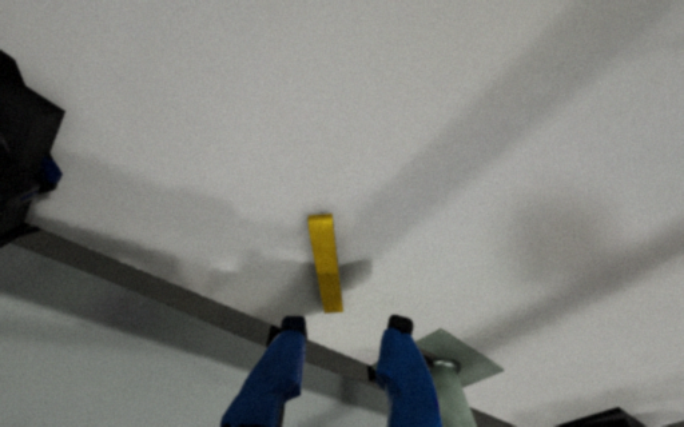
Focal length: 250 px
With the spot at x=156, y=114 as zero, what's the depth of the spot at x=344, y=414, in inches?
Answer: About 7.2 inches further away.
From the camera, how far is the bar near x=322, y=246, in inches?
Answer: It's about 5.3 inches away.
Next, the distance between the spot at x=344, y=414 and the bar near x=322, y=246. Report lengths in inches.
Answer: They're about 10.4 inches apart.
Of the spot at x=516, y=374 and the spot at x=226, y=262, is the latter farther from the camera?
Answer: No.
